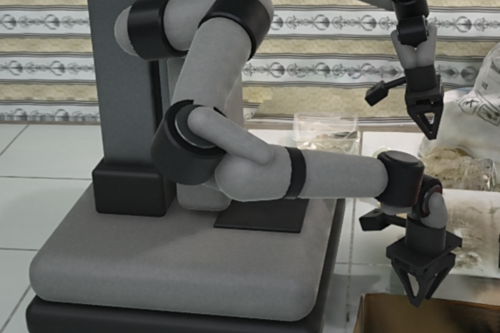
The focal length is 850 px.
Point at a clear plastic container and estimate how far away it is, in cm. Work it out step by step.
Pixel: (311, 126)
Opposite edges: (293, 126), (358, 126)
Size in the image = 358 − 293 = 65 px
Physical size ≈ 16.3 cm
Distance from the camera = focal length × physical size ÷ size in the image = 850 × 16.3 ÷ 65 = 213.2 cm
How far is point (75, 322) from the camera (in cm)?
137.9
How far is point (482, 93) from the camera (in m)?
1.985
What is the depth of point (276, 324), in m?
1.334
